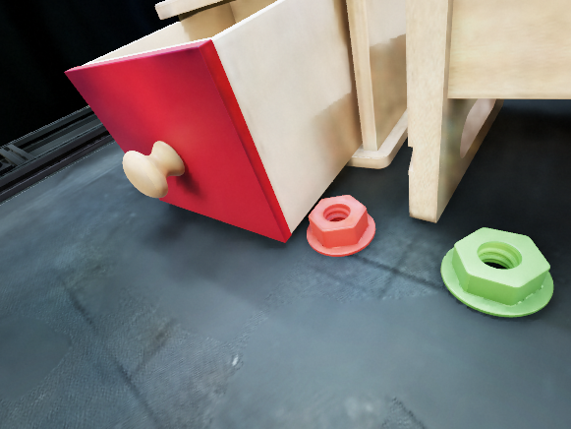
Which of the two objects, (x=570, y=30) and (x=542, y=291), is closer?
(x=570, y=30)

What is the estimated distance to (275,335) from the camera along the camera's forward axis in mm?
116

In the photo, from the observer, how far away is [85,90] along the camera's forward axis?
0.156 meters

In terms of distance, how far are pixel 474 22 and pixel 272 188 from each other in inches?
3.39

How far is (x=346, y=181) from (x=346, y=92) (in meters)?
0.050

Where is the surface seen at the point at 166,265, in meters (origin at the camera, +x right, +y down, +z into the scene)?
(-0.067, 0.029, 0.166)

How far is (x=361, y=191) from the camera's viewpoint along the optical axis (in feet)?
0.560

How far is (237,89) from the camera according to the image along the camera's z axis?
0.104 metres

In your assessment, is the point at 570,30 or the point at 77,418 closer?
the point at 570,30

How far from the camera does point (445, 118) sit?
0.110 metres

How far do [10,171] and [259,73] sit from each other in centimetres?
36.8

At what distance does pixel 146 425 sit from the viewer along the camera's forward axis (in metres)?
0.102

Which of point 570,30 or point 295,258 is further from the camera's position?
point 295,258

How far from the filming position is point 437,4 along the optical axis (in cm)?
8.7

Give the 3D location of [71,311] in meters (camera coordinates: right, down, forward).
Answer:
(-0.115, 0.052, 0.157)

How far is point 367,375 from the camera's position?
0.315 feet

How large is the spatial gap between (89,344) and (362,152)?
0.180 m
